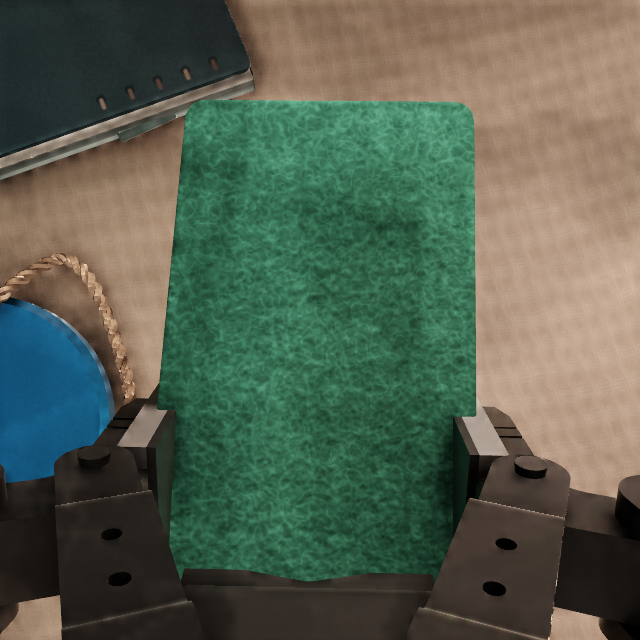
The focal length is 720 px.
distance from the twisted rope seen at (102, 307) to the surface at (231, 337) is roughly 18 cm
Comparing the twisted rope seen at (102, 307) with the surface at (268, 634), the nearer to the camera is the surface at (268, 634).
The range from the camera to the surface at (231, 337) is 14 cm.
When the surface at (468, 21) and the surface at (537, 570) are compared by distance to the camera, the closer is the surface at (537, 570).
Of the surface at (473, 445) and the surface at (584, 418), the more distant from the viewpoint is the surface at (584, 418).
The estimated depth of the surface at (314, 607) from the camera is 8 cm.
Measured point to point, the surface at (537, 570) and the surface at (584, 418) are 24 cm apart.
